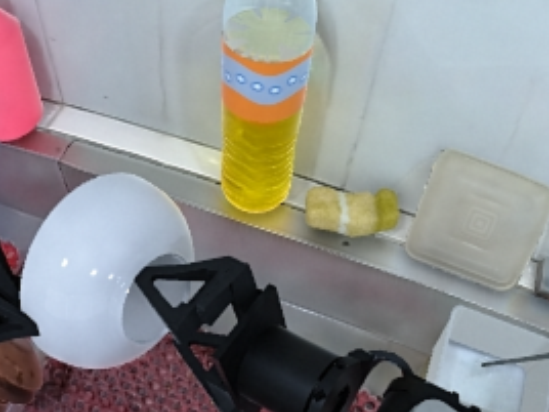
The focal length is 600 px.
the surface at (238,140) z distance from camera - 61.2 cm.
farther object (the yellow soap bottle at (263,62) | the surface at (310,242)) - The surface at (310,242).
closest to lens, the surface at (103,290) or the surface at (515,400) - The surface at (103,290).
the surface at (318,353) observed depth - 38.8 cm.
